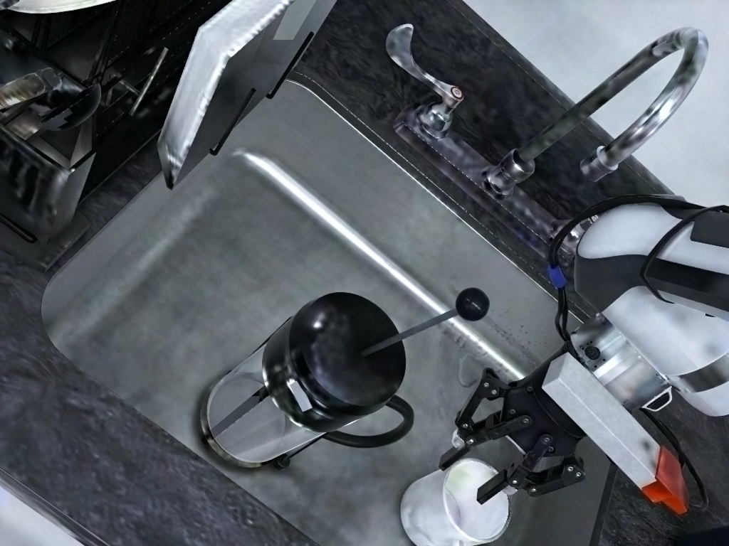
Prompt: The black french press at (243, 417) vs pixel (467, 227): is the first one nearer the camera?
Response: Yes.

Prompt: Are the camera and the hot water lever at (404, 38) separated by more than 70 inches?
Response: No.

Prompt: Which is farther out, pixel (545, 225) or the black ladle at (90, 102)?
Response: Pixel (545, 225) sits farther back.

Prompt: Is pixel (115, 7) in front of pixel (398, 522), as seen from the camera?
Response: Yes.

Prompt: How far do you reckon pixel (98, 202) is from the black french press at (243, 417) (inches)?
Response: ~8.5 inches

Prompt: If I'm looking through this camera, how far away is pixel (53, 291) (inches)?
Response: Approximately 23.4 inches.

